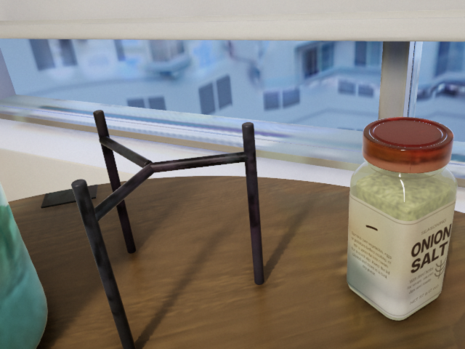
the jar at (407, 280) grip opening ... 2.1 inches.
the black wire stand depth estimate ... 8.9 inches.
